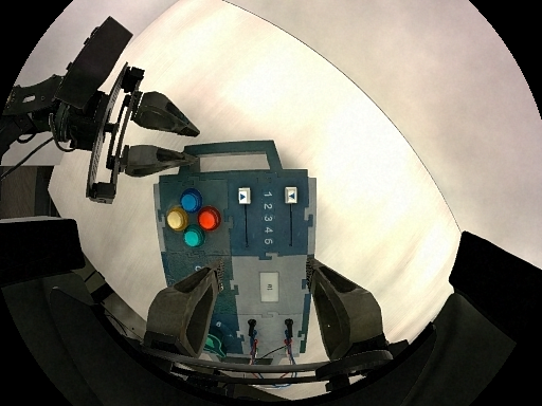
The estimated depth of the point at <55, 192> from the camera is 33 centimeters.
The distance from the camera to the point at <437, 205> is 33 centimeters.
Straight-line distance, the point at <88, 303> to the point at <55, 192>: 71 centimeters.
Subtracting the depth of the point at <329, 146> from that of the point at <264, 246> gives -7 centimeters.
